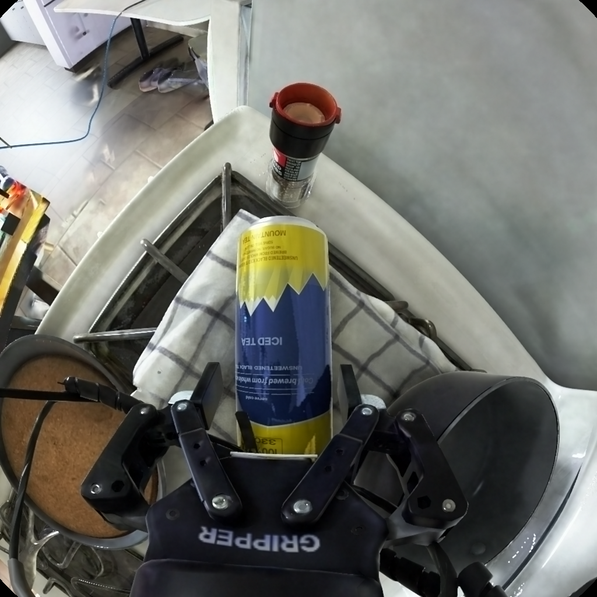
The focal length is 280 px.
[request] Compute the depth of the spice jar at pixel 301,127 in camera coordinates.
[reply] 13.9 centimetres
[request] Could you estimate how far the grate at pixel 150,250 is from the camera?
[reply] 19.4 centimetres
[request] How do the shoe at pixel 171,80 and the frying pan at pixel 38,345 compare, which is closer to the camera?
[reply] the frying pan
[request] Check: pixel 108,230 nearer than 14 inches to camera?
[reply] yes
